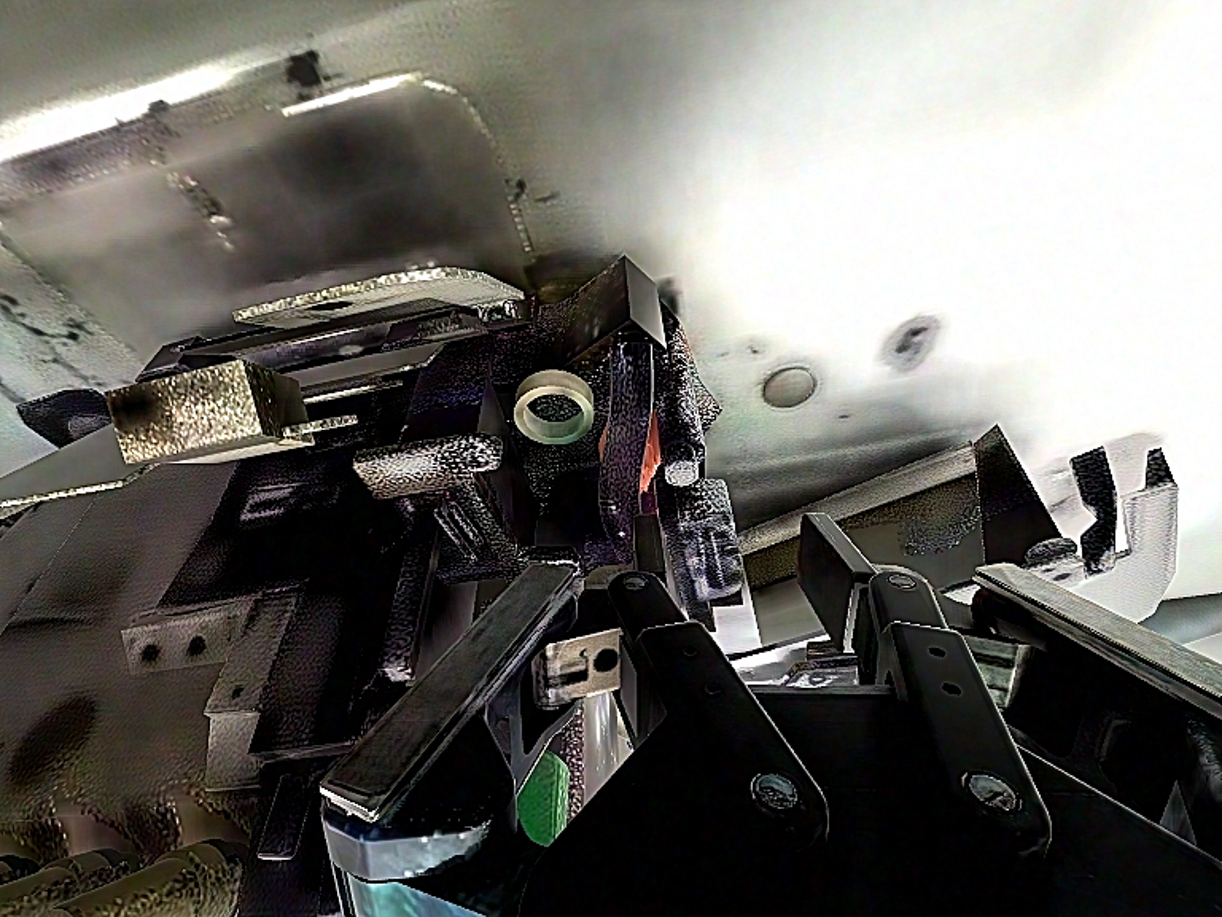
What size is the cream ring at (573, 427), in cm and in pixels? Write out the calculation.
Real size: about 3.2 cm
Opposite edges: (514, 406), (593, 406)
Apparent size = 593 - 514 = 79 px
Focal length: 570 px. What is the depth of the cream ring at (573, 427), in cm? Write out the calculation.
Distance from the camera = focal length * real size / apparent size = 570 * 3.2 / 79 = 23.1 cm
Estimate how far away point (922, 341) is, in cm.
28.7
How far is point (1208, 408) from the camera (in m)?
0.328
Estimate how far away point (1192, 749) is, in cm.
7.9
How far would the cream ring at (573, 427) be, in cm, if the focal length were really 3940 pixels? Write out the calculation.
Distance from the camera = focal length * real size / apparent size = 3940 * 3.2 / 79 = 159.6 cm
